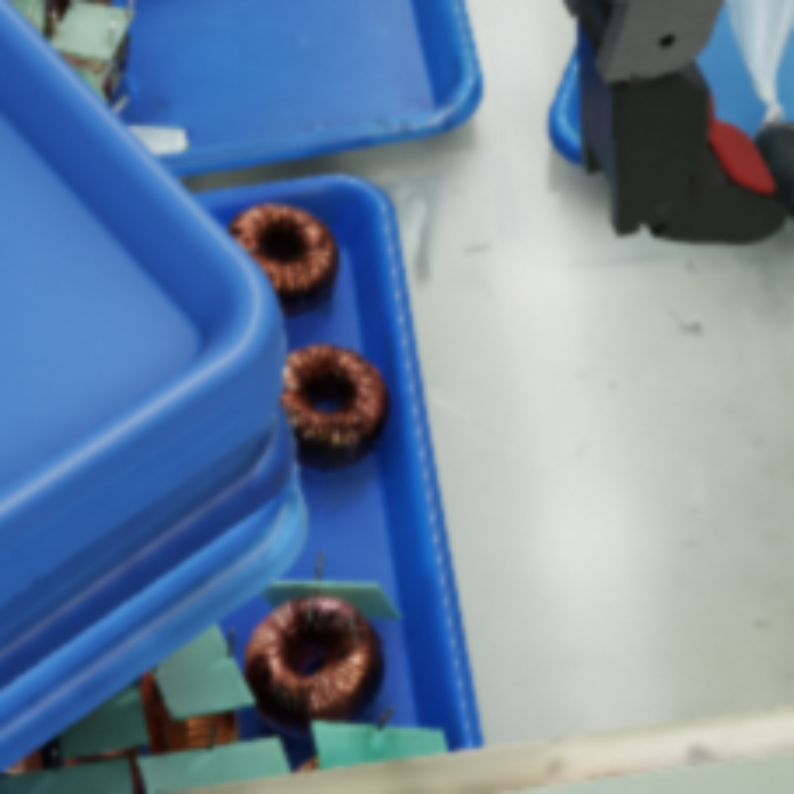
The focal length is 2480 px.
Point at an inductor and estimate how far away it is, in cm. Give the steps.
Position in the image: (355, 687)
Endpoints: (293, 737), (336, 584)
Span in pixels = √((336 - 293)² + (737 - 584)²) = 159 px
Real span ≈ 5.7 cm
Distance = focal length × real span / span in pixels = 2480 × 5.7 / 159 = 88.9 cm
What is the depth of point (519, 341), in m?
1.035
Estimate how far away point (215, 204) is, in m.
1.054
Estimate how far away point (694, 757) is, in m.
0.766
